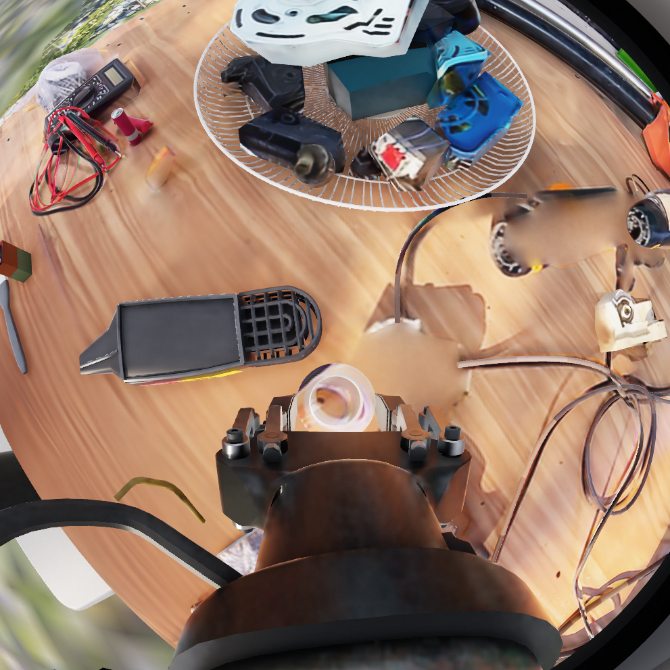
Please tell me the depth of the spot at (0, 296) as seen from the camera. about 26.6 cm
53 cm — is the white wire basket at pixel (252, 172) closer than that to the camera? True or false? true
depth from camera for the black plastic casing at pixel (144, 340) about 23.6 cm
Say which is nearer to the lens: the spot at (51, 576) or the blue plastic cover at pixel (482, 114). the blue plastic cover at pixel (482, 114)
